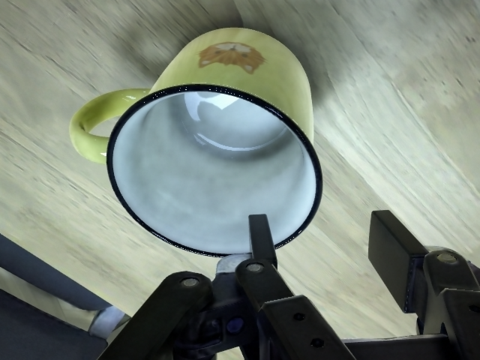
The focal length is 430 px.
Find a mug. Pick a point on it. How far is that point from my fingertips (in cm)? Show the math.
Where the fingertips would meet: at (318, 233), depth ≈ 17.2 cm
Mug: at (246, 102), depth ≈ 24.8 cm
Forward = object depth - fingertip depth = 24.8 - 17.2 = 7.6 cm
Right of the fingertips ≈ -2.7 cm
Down from the fingertips ≈ -6.5 cm
Distance = sqrt(forward^2 + right^2 + down^2) = sqrt(7.6^2 + (-2.7)^2 + (-6.5)^2) = 10.4 cm
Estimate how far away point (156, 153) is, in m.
0.23
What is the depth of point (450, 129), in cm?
25.4
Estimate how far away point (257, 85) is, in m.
0.18
